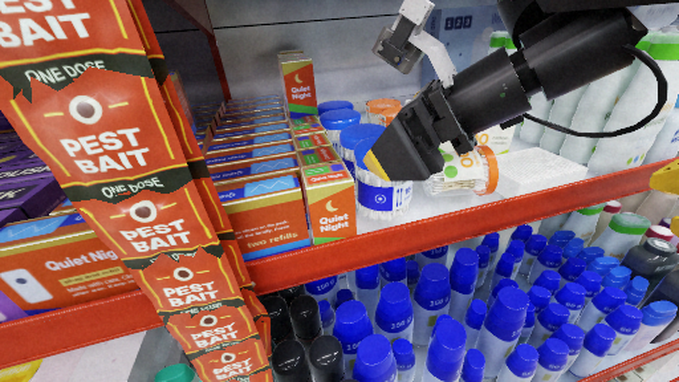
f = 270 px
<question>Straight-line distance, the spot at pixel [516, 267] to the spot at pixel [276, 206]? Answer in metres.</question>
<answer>0.589m</answer>
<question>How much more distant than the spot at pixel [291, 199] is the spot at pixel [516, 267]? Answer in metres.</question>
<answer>0.345m</answer>
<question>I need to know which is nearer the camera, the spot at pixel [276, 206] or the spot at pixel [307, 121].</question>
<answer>the spot at pixel [276, 206]</answer>
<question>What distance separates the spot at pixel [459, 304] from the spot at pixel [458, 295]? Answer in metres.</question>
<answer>0.023m</answer>
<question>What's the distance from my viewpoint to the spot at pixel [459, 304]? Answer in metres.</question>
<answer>0.481m</answer>
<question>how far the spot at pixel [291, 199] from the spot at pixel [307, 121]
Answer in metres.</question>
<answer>0.213m</answer>
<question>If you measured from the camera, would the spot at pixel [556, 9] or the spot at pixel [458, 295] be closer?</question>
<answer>the spot at pixel [556, 9]</answer>
